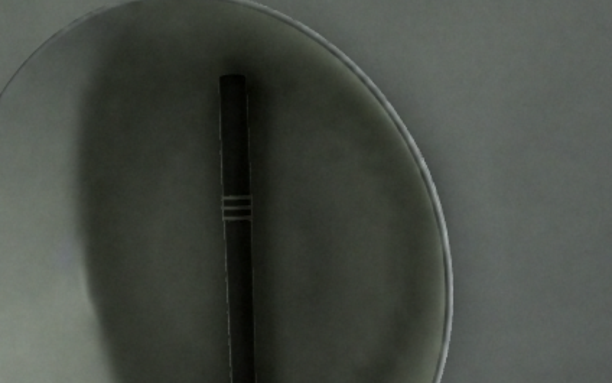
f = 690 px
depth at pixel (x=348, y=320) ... 10.0 inches.
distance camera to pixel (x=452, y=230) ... 9.7 inches.
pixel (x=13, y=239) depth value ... 10.0 inches.
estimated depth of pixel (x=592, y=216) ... 9.1 inches.
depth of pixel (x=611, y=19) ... 9.0 inches.
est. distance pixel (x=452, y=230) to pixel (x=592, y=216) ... 1.8 inches.
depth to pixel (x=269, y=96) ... 10.1 inches.
